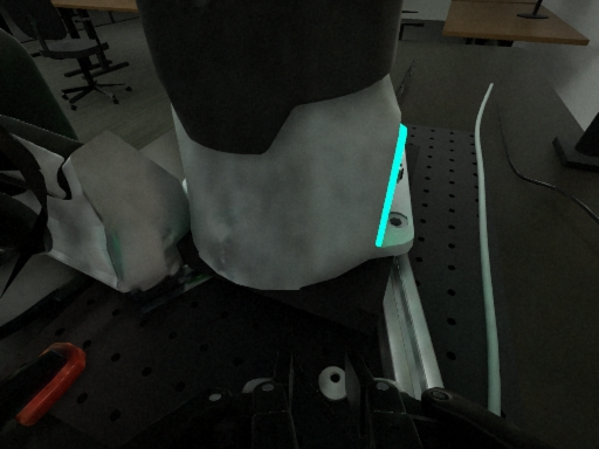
<question>Estimate the distance from the camera to the silver disc at column 338, row 388. [centimeters] Answer in JSON.</question>
<answer>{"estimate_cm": 17.2}</answer>
<question>Report the depth value at the spot at pixel column 69, row 170. [centimeters] Answer in JSON.</question>
<answer>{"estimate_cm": 13.2}</answer>
<question>Now find how far the silver disc at column 338, row 388 is from the spot at pixel column 69, row 170. [centimeters] Answer in JSON.</question>
<answer>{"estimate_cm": 17.9}</answer>
